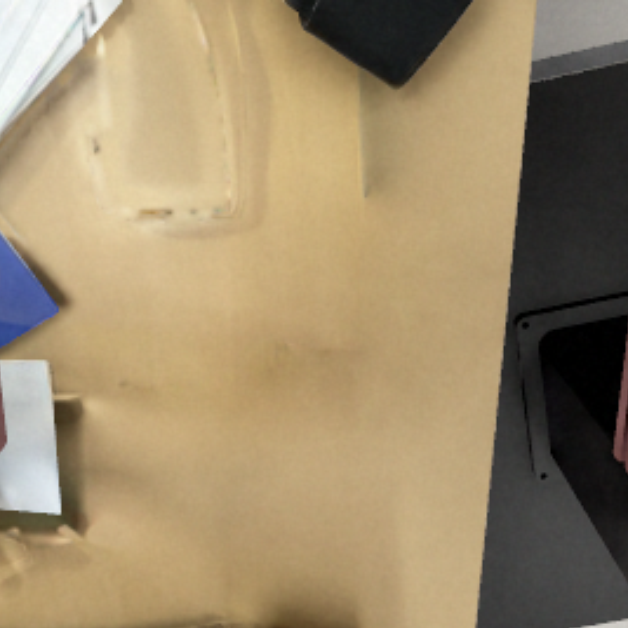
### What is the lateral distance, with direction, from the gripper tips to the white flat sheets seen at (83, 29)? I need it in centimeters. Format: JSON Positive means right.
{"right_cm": -7.0}

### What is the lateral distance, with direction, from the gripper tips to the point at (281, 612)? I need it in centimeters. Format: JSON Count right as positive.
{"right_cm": -1.5}

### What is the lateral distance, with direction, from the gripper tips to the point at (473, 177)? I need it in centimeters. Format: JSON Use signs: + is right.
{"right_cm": 5.2}

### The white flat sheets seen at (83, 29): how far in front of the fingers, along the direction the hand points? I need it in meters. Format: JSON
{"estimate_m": 0.148}

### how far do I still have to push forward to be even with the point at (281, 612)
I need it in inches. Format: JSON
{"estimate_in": 7.0}

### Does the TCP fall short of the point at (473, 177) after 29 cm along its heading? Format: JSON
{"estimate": false}

